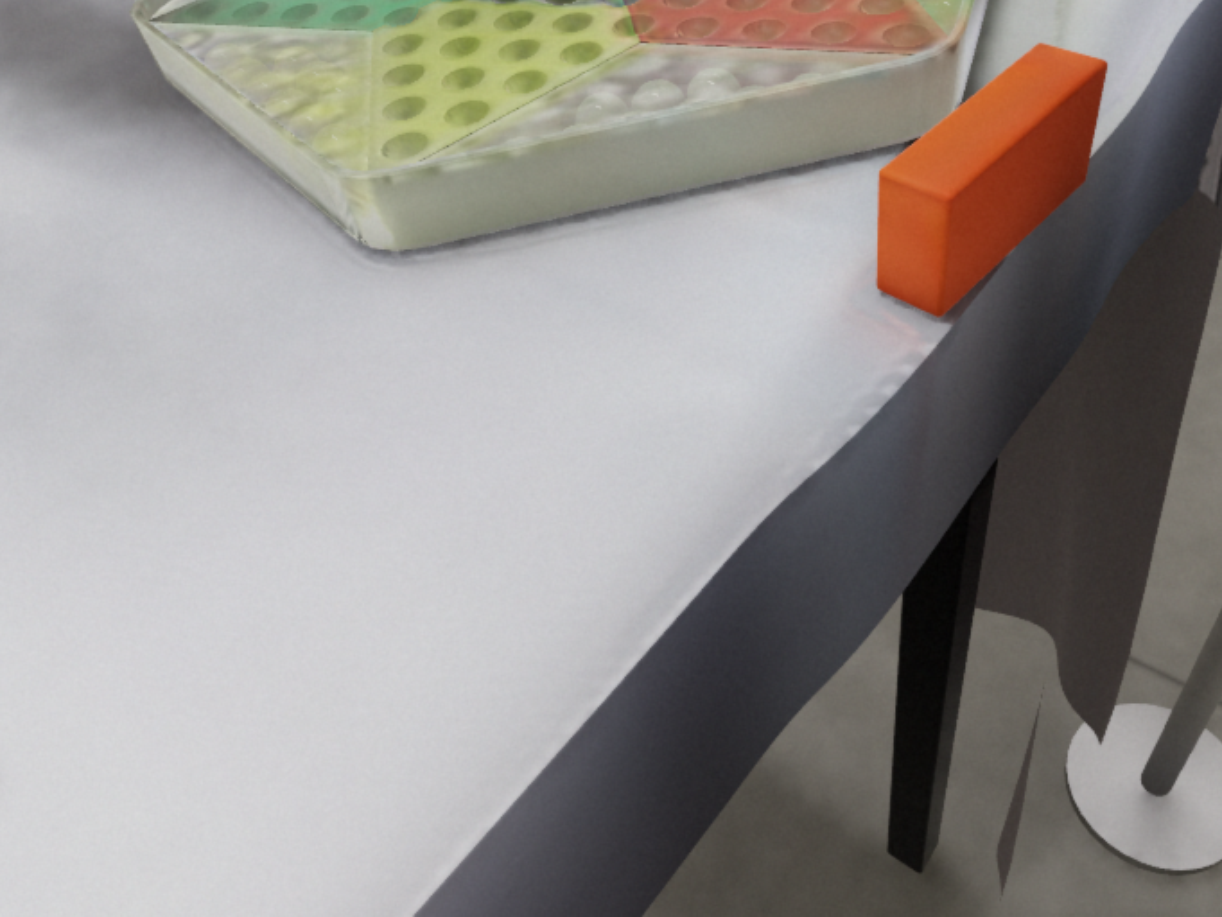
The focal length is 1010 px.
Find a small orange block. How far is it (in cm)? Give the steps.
Pixel: (969, 212)
Endpoints: (877, 275), (1104, 61)
Apparent size = √((1104 - 877)² + (275 - 61)²) = 312 px
Physical size ≈ 6.2 cm
Depth = focal length × physical size / apparent size = 1010 × 6.2 / 312 = 20.1 cm
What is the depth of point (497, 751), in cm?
15.0
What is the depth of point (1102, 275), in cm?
29.0
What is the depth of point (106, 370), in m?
0.22
